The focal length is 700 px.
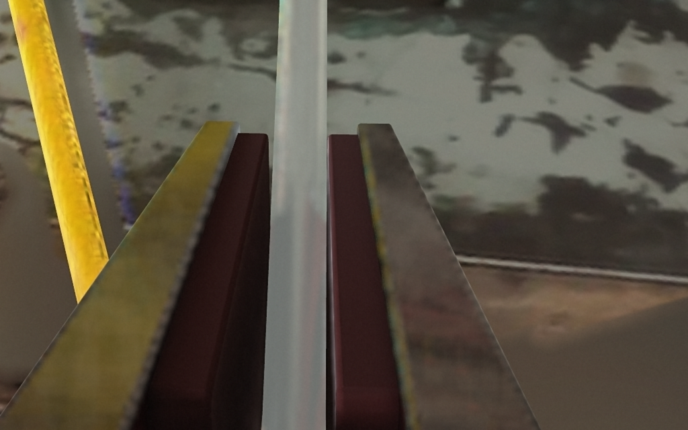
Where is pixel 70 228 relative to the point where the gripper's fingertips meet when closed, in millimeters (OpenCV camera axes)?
(-62, 1, 94)

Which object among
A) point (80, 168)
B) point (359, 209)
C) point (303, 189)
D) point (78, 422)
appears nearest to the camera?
point (78, 422)

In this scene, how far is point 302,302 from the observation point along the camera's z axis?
0.069m

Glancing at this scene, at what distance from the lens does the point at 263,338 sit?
66 millimetres

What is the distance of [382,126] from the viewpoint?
0.070 metres

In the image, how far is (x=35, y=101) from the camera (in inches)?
7.21

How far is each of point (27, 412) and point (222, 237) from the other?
0.78 inches

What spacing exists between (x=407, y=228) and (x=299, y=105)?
3.5cm

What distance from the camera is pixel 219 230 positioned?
0.162ft

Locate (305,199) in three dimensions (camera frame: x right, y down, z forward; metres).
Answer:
(-0.004, -0.002, 0.074)

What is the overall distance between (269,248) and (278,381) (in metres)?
0.015

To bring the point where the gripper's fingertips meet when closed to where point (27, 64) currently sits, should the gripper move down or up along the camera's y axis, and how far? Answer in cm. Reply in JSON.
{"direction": "up", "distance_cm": 4.3}

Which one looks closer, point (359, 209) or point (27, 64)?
point (359, 209)

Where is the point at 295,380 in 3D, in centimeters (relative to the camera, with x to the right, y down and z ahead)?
(-0.5, 1.5, 6.5)

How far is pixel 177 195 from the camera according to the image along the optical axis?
0.173ft

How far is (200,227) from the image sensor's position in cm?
4.9

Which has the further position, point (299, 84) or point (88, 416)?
point (299, 84)

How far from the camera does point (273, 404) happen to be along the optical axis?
6.5cm

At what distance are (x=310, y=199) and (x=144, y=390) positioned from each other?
4.3 cm

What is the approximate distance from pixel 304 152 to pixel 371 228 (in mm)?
28

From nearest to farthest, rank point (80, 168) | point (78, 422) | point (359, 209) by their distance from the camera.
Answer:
point (78, 422) < point (359, 209) < point (80, 168)

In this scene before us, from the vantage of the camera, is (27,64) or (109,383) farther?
(27,64)

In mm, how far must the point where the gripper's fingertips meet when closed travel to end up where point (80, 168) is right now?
121

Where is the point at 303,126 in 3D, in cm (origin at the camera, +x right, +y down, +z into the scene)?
(-0.5, -1.0, 7.8)

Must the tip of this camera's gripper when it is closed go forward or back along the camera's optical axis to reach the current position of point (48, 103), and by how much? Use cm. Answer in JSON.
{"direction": "forward", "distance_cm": 10.7}

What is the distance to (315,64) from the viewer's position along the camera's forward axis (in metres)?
0.082
